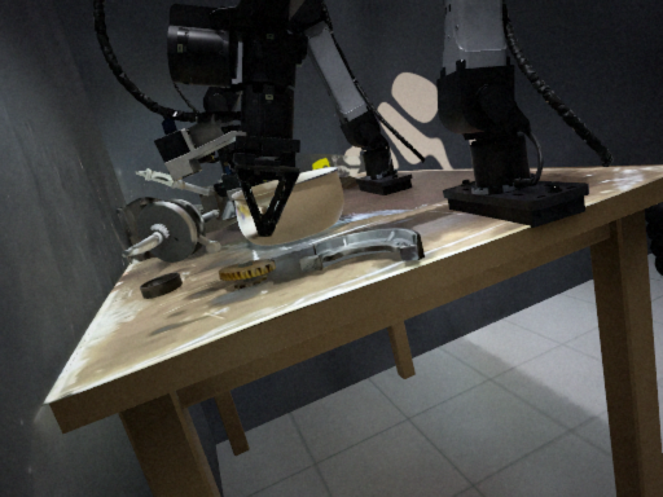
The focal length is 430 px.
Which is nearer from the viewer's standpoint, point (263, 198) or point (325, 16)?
point (263, 198)

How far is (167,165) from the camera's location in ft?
1.464

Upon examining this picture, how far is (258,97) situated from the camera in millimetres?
440

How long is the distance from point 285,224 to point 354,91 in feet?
1.351

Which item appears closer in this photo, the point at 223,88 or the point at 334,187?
the point at 223,88

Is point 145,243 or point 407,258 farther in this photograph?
point 145,243

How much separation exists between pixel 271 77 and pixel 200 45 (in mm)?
73

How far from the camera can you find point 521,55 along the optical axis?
0.444 meters

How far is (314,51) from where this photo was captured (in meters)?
0.865

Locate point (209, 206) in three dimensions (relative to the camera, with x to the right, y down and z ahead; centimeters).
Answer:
(-27.8, -9.5, 97.9)

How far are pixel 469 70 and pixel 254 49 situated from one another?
226mm

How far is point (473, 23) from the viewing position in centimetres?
45.5

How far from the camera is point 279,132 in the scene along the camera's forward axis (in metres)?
0.450

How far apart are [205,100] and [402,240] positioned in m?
0.576

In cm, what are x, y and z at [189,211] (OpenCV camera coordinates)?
(-24.1, -6.3, 73.4)

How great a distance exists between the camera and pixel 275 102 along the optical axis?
1.450ft

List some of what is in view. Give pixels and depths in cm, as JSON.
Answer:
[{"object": "yellow gear", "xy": [244, 275], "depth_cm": 46.6}, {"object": "steel crankshaft", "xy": [174, 237], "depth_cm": 72.0}, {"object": "brake shoe", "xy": [364, 242], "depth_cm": 47.7}, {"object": "dark round cap", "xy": [166, 284], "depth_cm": 54.2}]

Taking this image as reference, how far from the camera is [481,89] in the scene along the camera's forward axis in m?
0.456
